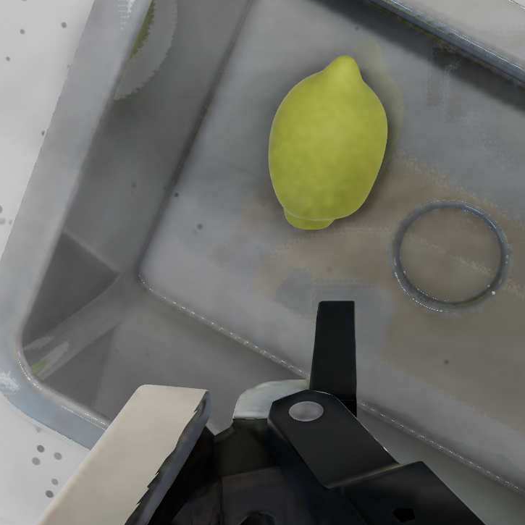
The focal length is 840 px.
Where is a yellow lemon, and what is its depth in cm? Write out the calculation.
Location: (326, 148)
Endpoints: (290, 91), (361, 204)
Span in the image = sqrt((361 - 290)**2 + (204 - 91)**2) = 133 px
True span ~ 4.4 cm
Distance from the camera = focal length * true span / span in the image = 840 * 4.4 / 133 = 27.8 cm
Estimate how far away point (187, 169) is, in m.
0.310
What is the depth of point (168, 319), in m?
0.319
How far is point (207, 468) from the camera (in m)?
0.111
